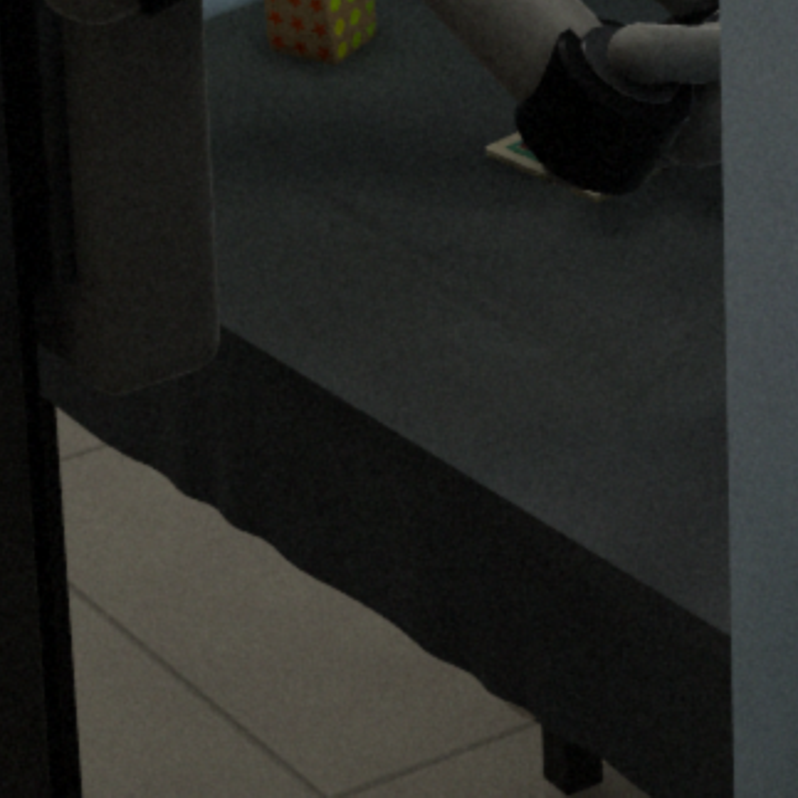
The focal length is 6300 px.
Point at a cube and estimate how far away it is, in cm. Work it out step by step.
Pixel: (312, 3)
Endpoints: (264, 8), (375, 8)
Apparent size = 375 − 264 = 111 px
True size ≈ 8.0 cm
Distance from the camera = focal length × true size / apparent size = 6300 × 8.0 / 111 = 454.1 cm
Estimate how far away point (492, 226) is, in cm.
427.3
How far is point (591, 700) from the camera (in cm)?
393.6
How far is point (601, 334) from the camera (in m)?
4.129
